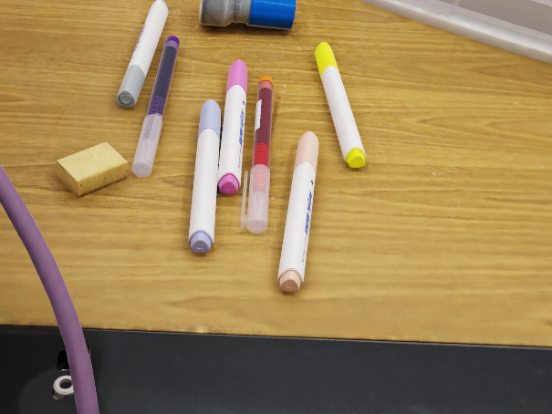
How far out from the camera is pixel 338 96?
0.569 m

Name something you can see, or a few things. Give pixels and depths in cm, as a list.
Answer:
- peach-capped marker pen [298,251]: 45.8 cm
- pink-capped marker pen [234,93]: 55.7 cm
- blue-capped marker pen [201,203]: 47.6 cm
- yellow-capped marker pen [336,92]: 57.3 cm
- dark purple pen [160,101]: 54.8 cm

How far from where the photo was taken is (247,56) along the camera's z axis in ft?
2.025

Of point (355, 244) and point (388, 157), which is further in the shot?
point (388, 157)

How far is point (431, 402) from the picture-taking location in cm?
40.7

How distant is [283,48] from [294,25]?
3.5 centimetres

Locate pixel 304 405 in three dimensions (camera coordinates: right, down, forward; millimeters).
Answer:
(12, 87, 398)

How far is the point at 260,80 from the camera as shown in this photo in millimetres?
581

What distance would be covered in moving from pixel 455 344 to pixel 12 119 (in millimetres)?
286

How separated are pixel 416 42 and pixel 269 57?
0.115 metres

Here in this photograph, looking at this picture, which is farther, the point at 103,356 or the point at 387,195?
the point at 387,195

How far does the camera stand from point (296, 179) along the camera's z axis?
50.5 centimetres

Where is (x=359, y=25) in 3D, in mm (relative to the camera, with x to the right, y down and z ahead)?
(62, -134, 668)

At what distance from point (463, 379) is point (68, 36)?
35.5 centimetres

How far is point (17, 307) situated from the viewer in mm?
426

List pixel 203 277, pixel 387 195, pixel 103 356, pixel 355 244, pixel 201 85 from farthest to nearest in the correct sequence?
pixel 201 85 → pixel 387 195 → pixel 355 244 → pixel 203 277 → pixel 103 356

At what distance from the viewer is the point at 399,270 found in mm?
475

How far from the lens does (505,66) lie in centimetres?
64.7
